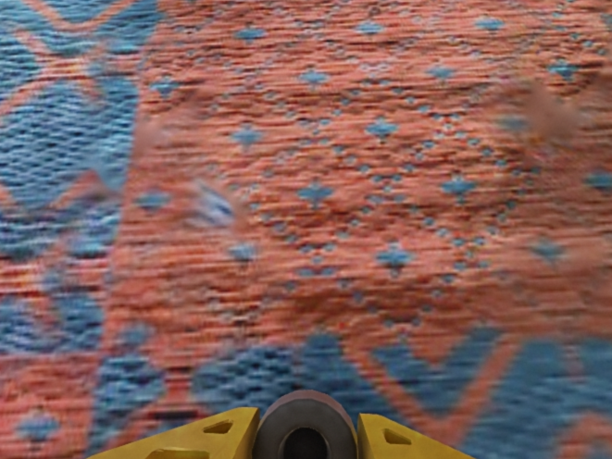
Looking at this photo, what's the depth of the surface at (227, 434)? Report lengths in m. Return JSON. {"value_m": 0.077}
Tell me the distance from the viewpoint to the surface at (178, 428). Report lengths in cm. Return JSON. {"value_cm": 7.8}
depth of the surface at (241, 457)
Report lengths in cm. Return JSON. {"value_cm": 7.6}
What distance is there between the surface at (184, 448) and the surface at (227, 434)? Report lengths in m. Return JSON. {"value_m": 0.009}
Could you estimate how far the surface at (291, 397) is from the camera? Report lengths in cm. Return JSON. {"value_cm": 9.0}
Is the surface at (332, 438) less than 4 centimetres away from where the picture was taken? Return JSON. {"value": false}
